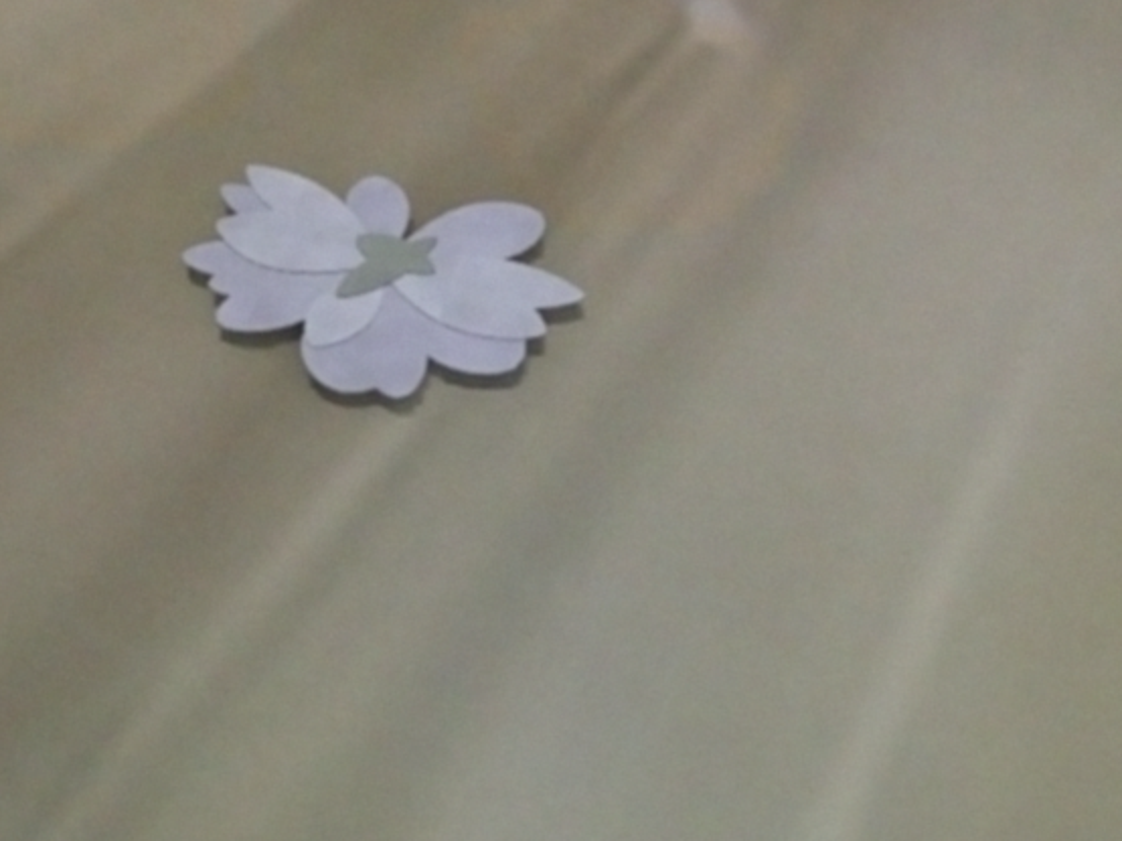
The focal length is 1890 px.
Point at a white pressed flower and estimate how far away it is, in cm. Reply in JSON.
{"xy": [290, 248], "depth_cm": 17.6}
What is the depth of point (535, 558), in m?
0.15
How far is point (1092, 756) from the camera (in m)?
0.14
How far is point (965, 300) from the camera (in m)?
0.18
